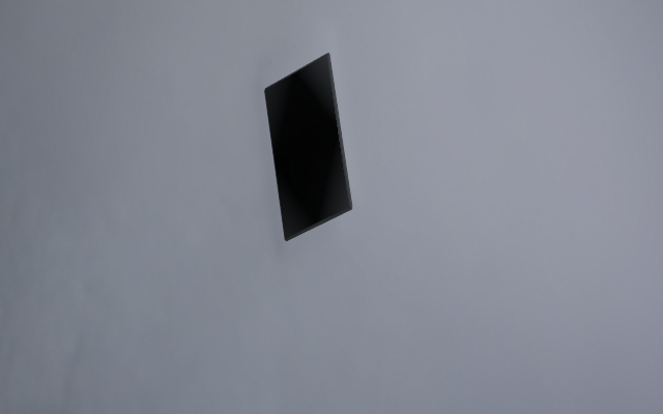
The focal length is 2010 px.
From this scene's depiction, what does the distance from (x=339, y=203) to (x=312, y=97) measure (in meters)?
0.101

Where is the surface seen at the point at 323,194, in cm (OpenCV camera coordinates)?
(-0.6, -1.1, 166.4)

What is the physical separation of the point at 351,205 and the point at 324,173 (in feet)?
0.145

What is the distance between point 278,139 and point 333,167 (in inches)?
3.03

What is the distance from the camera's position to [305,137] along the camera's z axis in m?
1.690

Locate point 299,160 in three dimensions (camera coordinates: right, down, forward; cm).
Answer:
(-2.7, -3.9, 169.1)

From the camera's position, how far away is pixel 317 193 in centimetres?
167.0

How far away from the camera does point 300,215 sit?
1681 mm

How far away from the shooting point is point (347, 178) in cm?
164.7

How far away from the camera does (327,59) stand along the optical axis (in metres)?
1.683

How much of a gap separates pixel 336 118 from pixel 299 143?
4.7cm

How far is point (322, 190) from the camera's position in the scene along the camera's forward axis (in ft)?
5.464

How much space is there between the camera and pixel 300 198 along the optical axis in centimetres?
168.4

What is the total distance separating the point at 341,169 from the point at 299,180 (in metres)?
0.051

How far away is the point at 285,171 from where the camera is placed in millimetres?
1703

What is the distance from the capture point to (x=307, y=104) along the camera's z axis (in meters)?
1.694

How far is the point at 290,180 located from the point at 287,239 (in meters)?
0.050

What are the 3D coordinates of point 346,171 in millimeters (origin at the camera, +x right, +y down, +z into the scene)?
(12, -29, 1649)
